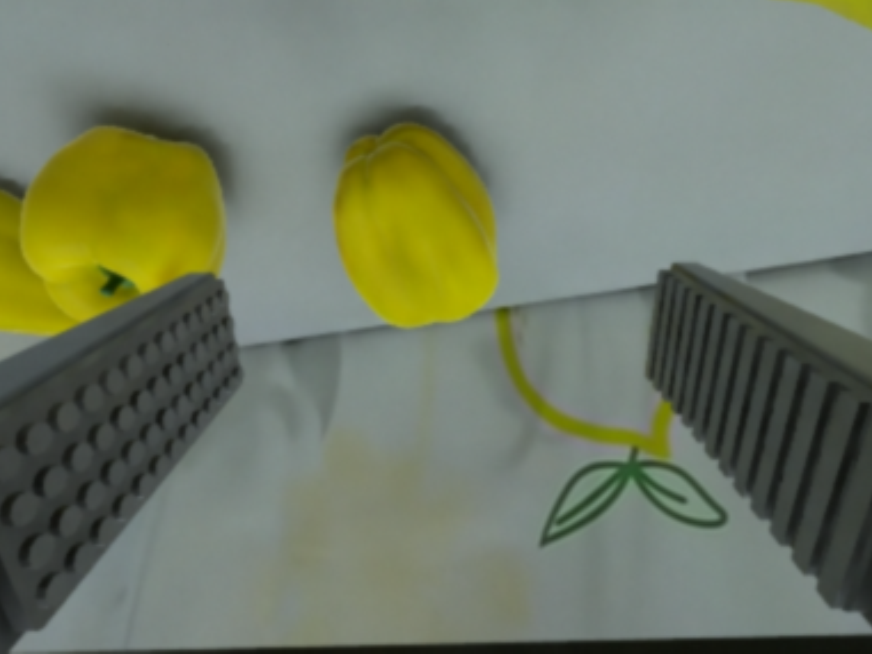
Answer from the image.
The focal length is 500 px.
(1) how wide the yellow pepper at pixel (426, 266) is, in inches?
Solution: 3.0
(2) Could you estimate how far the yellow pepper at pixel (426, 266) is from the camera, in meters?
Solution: 0.213
